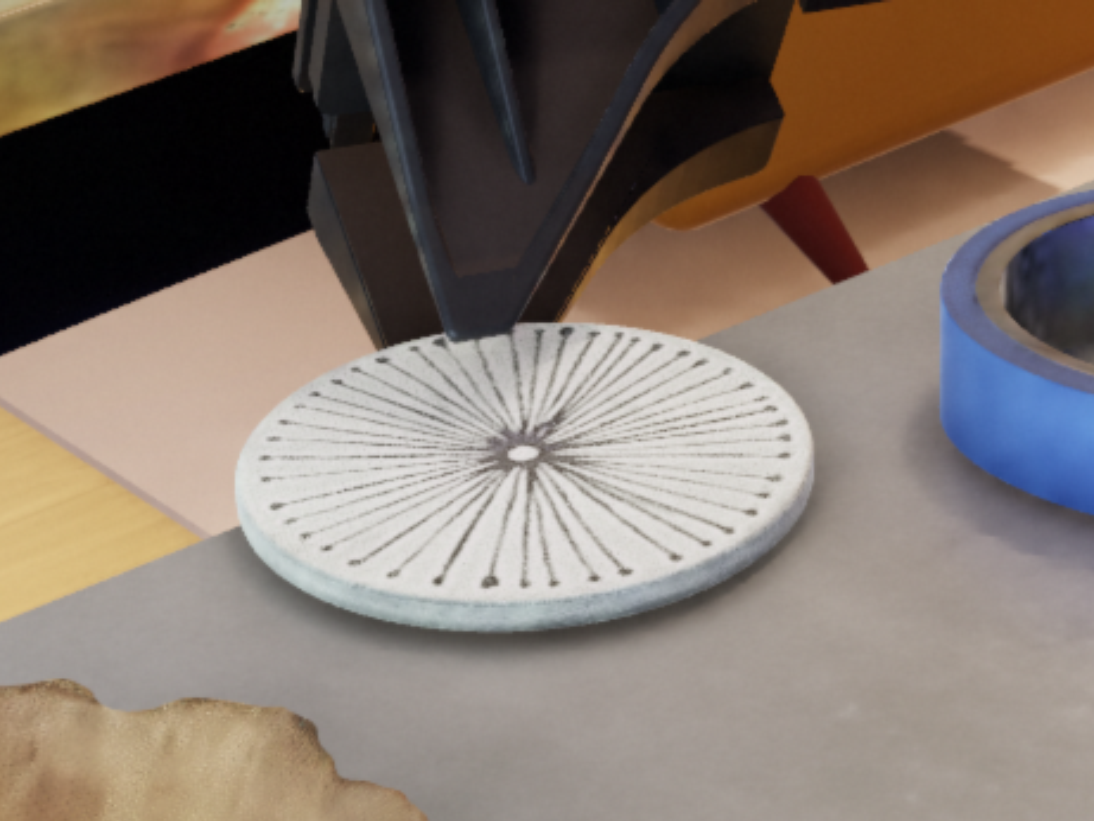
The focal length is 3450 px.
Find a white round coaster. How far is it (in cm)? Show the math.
Pixel: (708, 480)
Edges: (234, 476), (813, 476)
Span in the image = 813 - 234 = 579 px
Real span ≈ 10.4 cm
Depth = focal length × real span / span in the image = 3450 × 10.4 / 579 = 62.0 cm
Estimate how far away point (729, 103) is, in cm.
73.0
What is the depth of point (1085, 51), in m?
2.43
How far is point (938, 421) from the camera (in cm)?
64.6
